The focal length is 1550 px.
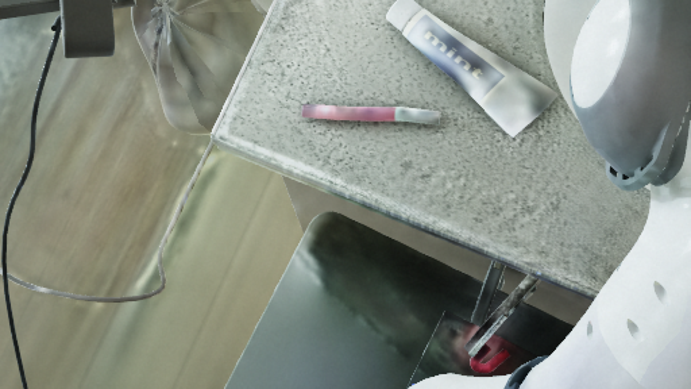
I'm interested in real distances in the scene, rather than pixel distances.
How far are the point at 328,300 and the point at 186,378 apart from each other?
2.702 ft

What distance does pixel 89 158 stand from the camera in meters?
2.32

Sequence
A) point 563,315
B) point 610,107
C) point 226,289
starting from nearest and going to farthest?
1. point 610,107
2. point 563,315
3. point 226,289

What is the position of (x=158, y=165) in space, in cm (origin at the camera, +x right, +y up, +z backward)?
(-27.9, 4.3, -231.2)

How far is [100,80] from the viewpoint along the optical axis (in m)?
2.35

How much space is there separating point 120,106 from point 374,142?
1041 millimetres

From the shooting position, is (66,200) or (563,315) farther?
(66,200)

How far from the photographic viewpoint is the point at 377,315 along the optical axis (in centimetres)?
144.1

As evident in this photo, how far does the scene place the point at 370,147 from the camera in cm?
136.9

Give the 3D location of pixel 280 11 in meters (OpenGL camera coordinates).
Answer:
(-0.060, 0.166, -1.408)

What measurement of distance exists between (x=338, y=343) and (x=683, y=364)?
2.085 feet

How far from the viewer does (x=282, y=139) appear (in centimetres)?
137.6

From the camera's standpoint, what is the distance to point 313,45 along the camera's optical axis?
4.584 feet

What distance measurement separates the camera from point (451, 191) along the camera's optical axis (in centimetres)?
135.4

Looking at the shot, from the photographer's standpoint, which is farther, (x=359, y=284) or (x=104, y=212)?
(x=104, y=212)

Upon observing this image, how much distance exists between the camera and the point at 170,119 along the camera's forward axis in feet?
7.21

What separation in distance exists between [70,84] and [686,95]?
1661 millimetres
